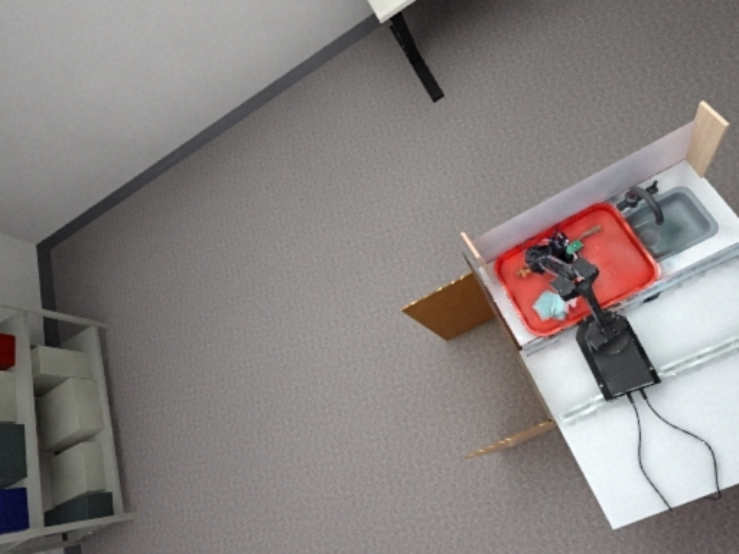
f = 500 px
[request] Estimate the real-world distance between the brown panel seen at (x=456, y=319) and the teal cloth seen at (x=546, y=310). Answer in meters. Roughly is fine.
[reply] About 0.6 m.
[request] Tell me which of the spot at (x=267, y=497) and the teal cloth seen at (x=546, y=310) is more distant from the lens.
[reply] The spot at (x=267, y=497).
[request] Depth estimate for the brown panel seen at (x=456, y=319), please. Answer in meters. Roughly is fine.
[reply] About 2.1 m.
